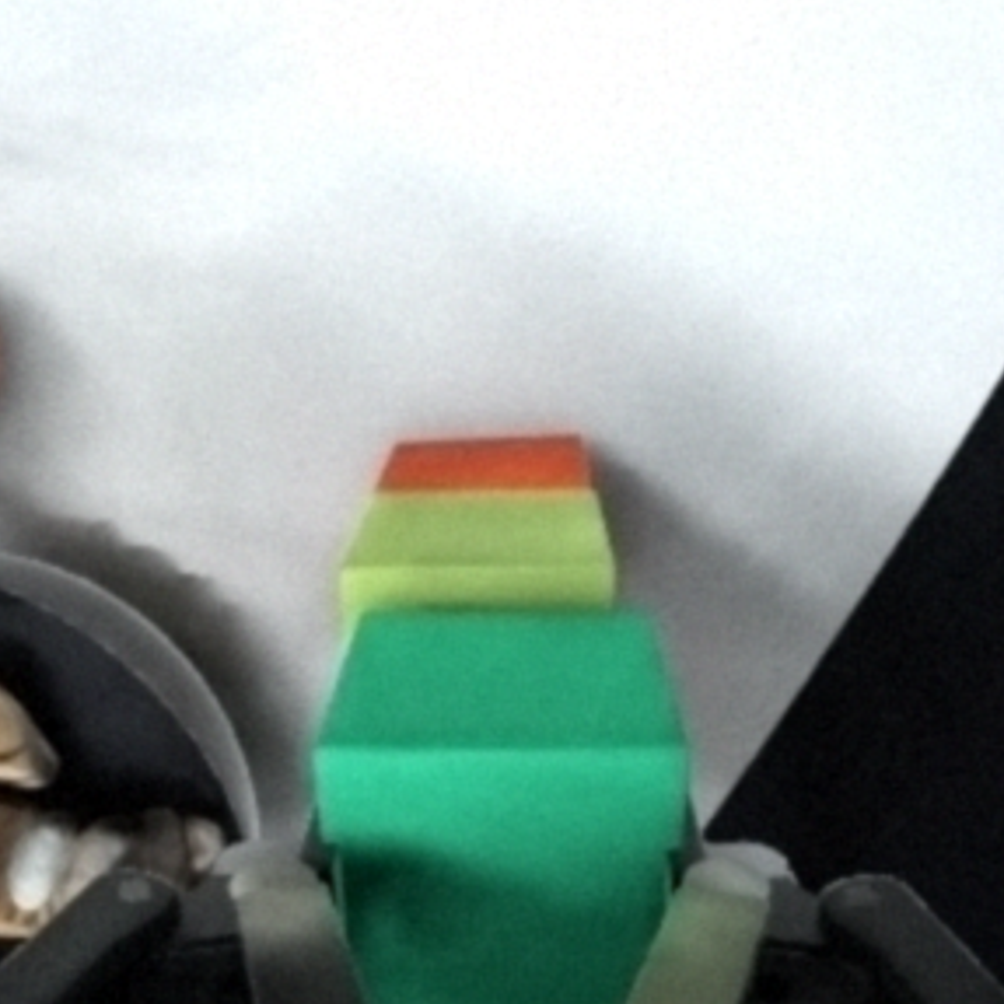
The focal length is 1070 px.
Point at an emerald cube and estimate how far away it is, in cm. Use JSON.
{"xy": [491, 743], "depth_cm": 14.8}
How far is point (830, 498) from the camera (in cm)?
30.9
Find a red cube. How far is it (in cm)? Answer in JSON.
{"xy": [505, 463], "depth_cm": 27.1}
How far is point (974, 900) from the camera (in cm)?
29.5
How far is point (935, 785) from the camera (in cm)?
32.2
